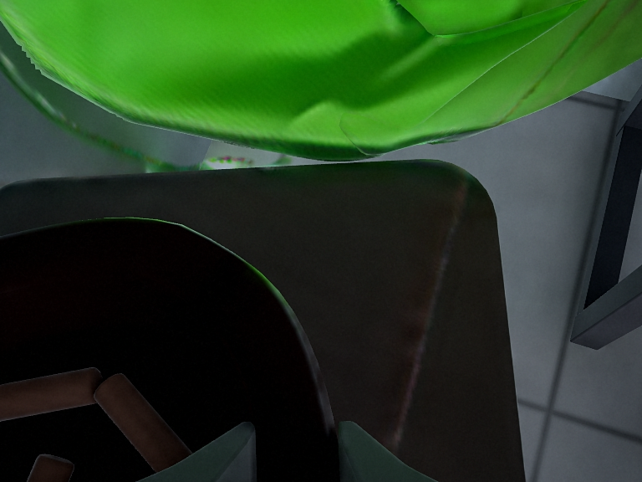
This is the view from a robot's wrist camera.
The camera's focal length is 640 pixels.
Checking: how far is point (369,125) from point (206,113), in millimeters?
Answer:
87 millimeters
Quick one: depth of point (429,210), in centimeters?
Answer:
33.8 centimeters
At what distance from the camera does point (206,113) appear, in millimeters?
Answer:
336 millimeters
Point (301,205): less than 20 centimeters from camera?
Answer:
no
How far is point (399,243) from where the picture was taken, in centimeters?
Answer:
33.4 centimeters
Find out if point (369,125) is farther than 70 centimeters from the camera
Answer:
no
